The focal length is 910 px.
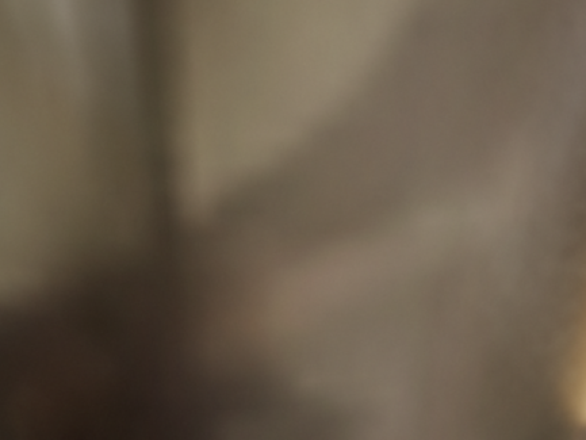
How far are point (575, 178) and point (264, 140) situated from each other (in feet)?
0.076

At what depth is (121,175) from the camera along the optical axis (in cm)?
5.3

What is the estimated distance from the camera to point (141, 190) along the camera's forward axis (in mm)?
54

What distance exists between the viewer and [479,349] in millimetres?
63

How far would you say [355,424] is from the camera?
0.061 metres

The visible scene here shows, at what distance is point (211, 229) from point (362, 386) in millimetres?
15

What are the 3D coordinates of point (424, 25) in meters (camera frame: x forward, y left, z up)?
(0.054, -0.008, 0.011)

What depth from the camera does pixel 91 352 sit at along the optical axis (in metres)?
0.057

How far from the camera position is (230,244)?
55mm

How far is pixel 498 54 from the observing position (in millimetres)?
56

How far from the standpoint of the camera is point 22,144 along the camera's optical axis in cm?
5.3

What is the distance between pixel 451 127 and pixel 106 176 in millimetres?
21

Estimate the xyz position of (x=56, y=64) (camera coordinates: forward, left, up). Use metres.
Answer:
(0.051, 0.014, 0.009)

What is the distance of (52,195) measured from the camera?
0.177 ft

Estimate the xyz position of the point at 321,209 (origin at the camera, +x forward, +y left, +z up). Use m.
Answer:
(0.056, -0.002, 0.001)
